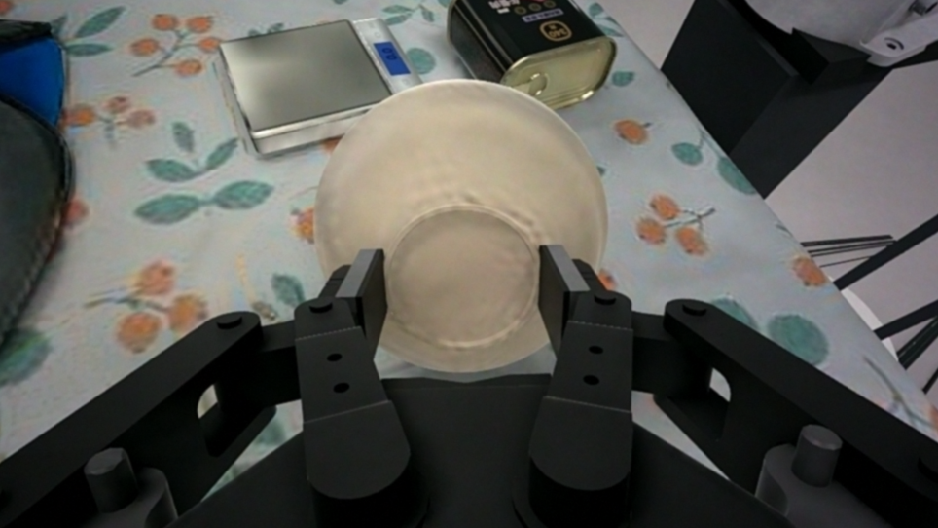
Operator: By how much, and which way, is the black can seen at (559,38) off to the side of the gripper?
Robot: 6.8 cm to the right, approximately.
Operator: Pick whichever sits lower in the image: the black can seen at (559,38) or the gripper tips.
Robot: In the image, the gripper tips appear lower than the black can seen at (559,38).
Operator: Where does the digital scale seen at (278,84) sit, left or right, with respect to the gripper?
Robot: From what I can see, left.
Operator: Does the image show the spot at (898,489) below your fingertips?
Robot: Yes.
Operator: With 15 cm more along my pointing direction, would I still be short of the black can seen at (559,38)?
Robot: yes
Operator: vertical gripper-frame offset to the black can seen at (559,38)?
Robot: Moving 8.1 cm up aligns it.
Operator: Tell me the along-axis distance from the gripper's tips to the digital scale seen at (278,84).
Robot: 21.6 cm or so.
